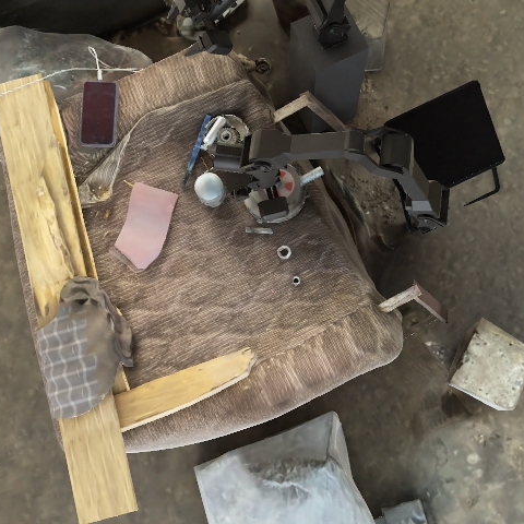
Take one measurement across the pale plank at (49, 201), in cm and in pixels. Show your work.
Real size ≈ 12.2 cm
Edges: (15, 209), (69, 198)
Size in the image = √((69 - 15)² + (209 - 198)²) = 55 px
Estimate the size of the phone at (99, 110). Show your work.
Real size ≈ 15.7 cm
Edges: (97, 147), (101, 80)
Size in the image = √((101 - 97)² + (147 - 80)²) = 67 px
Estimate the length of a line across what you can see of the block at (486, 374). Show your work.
Real size ≈ 17.8 cm
Edges: (475, 398), (508, 333)
Size in the image = √((508 - 475)² + (398 - 333)²) = 73 px
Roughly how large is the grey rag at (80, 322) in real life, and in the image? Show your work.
Real size ≈ 27.0 cm
Edges: (71, 278), (97, 403)
Size in the image = √((97 - 71)² + (403 - 278)²) = 128 px
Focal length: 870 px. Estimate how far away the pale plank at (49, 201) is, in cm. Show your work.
Distance from the camera = focal length × real size / size in the image = 870 × 12.2 / 55 = 193.0 cm
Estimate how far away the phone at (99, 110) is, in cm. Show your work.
Distance from the camera = focal length × real size / size in the image = 870 × 15.7 / 67 = 203.9 cm
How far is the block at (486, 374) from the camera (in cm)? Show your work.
Distance from the camera = focal length × real size / size in the image = 870 × 17.8 / 73 = 212.1 cm
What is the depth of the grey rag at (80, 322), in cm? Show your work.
Distance from the camera = focal length × real size / size in the image = 870 × 27.0 / 128 = 183.5 cm
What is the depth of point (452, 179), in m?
2.180
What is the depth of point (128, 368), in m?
1.913
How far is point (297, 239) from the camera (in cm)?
195.0
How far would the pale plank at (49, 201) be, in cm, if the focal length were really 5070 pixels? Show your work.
Distance from the camera = focal length × real size / size in the image = 5070 × 12.2 / 55 = 1124.6 cm
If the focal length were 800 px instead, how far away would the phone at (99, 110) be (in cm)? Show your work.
Distance from the camera = focal length × real size / size in the image = 800 × 15.7 / 67 = 187.5 cm
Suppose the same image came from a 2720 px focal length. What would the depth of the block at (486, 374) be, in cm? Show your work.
Distance from the camera = focal length × real size / size in the image = 2720 × 17.8 / 73 = 663.2 cm
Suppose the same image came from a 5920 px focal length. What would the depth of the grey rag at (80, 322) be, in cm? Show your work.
Distance from the camera = focal length × real size / size in the image = 5920 × 27.0 / 128 = 1248.8 cm
